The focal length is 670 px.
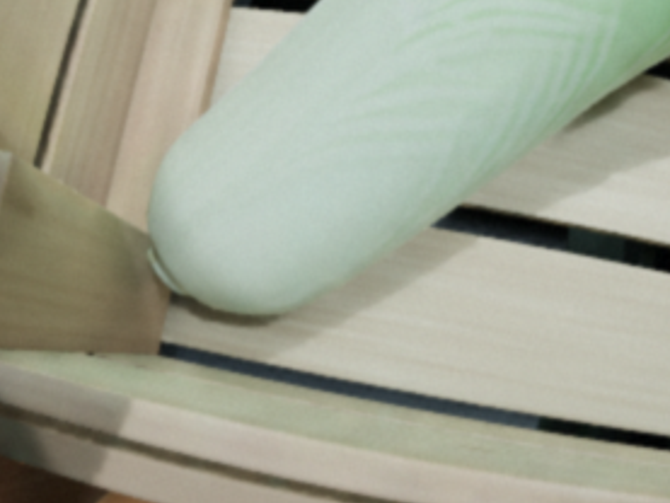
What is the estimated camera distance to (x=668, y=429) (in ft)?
0.699

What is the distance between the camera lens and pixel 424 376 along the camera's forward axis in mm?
219

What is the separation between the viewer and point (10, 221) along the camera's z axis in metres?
0.114

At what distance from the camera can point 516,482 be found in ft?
0.310

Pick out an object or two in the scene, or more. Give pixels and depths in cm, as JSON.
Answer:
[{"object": "green cabbage", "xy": [354, 124], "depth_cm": 15.3}]

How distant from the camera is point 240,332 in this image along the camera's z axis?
0.732 ft

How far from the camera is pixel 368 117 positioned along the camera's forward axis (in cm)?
15.1

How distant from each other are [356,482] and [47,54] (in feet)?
0.444

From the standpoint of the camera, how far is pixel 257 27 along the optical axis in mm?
241

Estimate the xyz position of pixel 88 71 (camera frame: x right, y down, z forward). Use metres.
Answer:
(-0.073, -0.055, 0.188)

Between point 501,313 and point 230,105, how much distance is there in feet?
0.371

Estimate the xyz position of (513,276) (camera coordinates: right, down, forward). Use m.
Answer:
(0.061, 0.008, 0.223)

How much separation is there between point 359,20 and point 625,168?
12.6 cm

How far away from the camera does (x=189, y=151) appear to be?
17.5 cm

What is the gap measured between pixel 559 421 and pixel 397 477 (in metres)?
0.775

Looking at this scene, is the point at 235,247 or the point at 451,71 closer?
the point at 451,71
